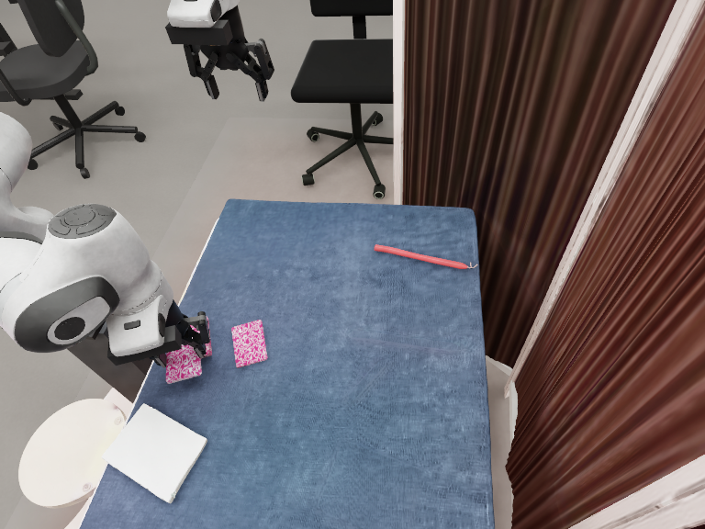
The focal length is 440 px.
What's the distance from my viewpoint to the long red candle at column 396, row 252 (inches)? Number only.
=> 36.9
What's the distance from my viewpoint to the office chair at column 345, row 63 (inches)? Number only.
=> 74.9
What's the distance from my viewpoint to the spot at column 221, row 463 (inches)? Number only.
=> 27.8
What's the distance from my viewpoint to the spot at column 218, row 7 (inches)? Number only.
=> 25.4
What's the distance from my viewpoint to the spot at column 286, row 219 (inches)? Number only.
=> 41.0
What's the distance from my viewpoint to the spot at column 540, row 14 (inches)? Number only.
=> 26.7
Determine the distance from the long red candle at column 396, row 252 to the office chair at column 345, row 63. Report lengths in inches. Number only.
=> 50.4
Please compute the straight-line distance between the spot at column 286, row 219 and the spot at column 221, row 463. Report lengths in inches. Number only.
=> 21.3
